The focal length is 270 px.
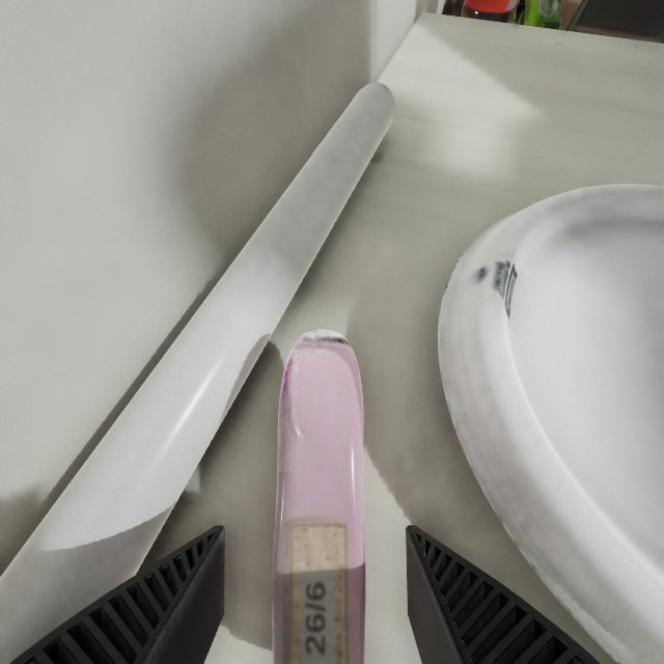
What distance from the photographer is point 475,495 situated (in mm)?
114

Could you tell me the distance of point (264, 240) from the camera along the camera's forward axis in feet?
0.433

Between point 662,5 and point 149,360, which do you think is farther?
point 662,5

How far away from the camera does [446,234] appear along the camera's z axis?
18.2 centimetres

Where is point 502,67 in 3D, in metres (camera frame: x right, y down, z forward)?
(0.187, -0.290, 0.294)

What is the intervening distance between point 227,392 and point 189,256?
0.237 feet

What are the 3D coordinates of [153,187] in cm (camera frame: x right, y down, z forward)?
(-7.7, -6.2, 11.5)

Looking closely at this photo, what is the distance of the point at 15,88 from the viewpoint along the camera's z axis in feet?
0.242

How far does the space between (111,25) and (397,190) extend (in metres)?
0.167

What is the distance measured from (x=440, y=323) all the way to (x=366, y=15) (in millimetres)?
277

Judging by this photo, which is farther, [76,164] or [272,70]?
[272,70]

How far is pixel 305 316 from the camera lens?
15.3cm

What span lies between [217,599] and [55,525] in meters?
0.053

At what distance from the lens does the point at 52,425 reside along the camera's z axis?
0.096m

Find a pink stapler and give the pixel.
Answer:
(325, 481)

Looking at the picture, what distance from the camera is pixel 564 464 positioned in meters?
0.083

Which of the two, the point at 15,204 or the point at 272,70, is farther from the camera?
the point at 272,70

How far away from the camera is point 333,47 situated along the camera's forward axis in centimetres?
19.4

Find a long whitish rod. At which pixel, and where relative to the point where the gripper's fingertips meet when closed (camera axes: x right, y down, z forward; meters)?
[107, 498], offset (-0.065, -0.023, -0.005)
